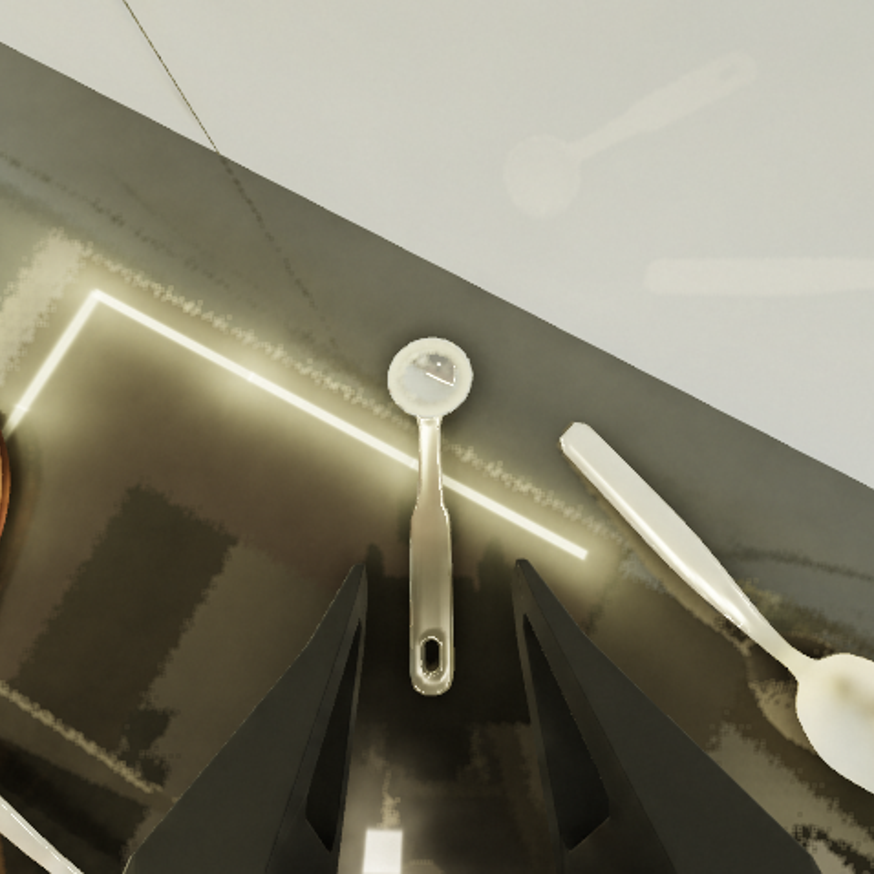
Input: can u tell if pixel x=778, y=564 is left or right of gripper
Output: Right
Input: Is the tiny silver measuring spoon at pixel x=430, y=395 inside 5 centimeters of the manipulator's finger tips? Yes or no?
Output: No
Input: need to line the fingers up with pixel x=48, y=88, which way, left or right?
Output: Left
Input: How far is pixel x=778, y=564 beyond where the jaws currently end, along the gripper axis? No need to be exact.
Output: About 1 centimeter
Input: Check the distance from my fingertips to pixel x=415, y=256. No need to be exact.
Output: About 12 centimeters
